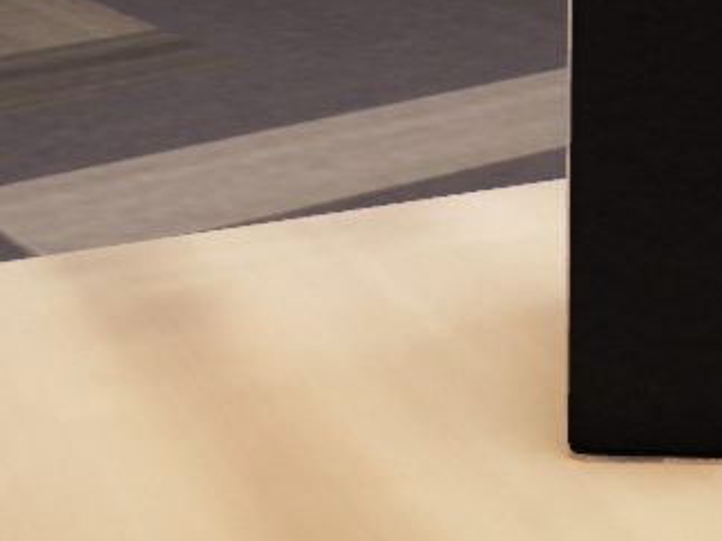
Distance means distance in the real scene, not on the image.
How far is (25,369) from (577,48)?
0.10 metres

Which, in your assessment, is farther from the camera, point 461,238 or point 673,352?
point 461,238

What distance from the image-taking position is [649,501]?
0.24 m

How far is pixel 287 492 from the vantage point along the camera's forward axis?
0.793ft

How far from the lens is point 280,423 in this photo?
260mm

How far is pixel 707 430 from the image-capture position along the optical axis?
0.800 feet

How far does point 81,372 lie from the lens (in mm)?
278

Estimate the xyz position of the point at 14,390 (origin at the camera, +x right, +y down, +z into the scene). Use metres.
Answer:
(-0.048, 0.017, 0.273)

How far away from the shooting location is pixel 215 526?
23.4 cm

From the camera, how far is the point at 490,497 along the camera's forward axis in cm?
23.9

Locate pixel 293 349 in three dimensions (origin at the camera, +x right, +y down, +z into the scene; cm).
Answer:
(-1.0, 1.1, 28.3)

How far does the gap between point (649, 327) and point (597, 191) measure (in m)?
0.02

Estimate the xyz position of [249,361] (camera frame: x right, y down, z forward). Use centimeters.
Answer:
(-1.6, 1.3, 28.0)

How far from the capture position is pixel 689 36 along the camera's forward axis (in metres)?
0.23

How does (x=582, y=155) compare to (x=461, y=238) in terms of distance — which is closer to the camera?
(x=582, y=155)

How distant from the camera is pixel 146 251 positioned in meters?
0.32

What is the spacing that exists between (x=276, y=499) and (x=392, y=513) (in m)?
0.01

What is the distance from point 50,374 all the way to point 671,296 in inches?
3.60

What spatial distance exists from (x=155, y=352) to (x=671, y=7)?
97 mm
